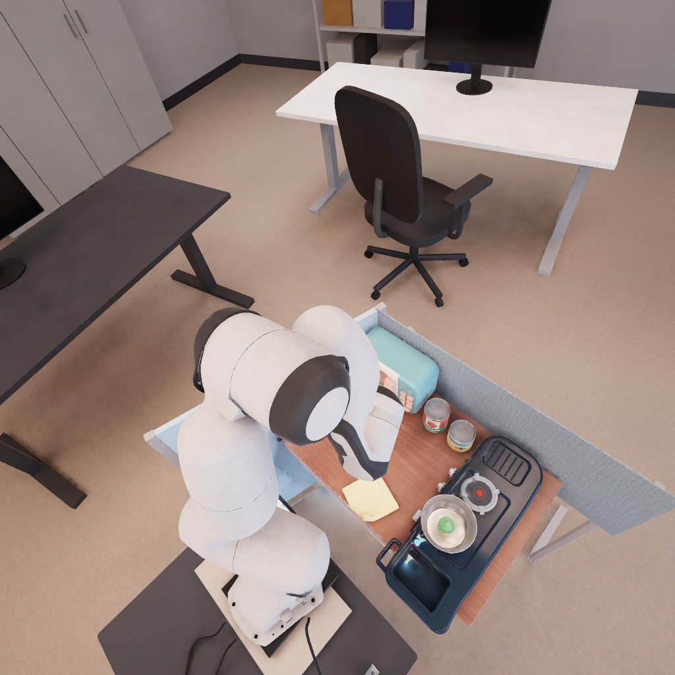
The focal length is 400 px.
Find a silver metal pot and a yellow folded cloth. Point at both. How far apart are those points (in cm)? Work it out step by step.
Silver metal pot: at (439, 506), depth ~ 91.7 cm
Yellow folded cloth: at (374, 494), depth ~ 99.2 cm
Offset in the image plane ~ 14.2 cm
Depth offset = 99.2 - 91.7 = 7.5 cm
Distance = sqrt(offset in the image plane**2 + depth offset**2) = sqrt(14.2**2 + 7.5**2) = 16.1 cm
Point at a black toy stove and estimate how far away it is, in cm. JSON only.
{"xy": [447, 579], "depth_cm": 84.0}
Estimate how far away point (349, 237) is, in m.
2.72
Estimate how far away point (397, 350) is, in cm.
106.9
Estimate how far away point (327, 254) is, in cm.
264.2
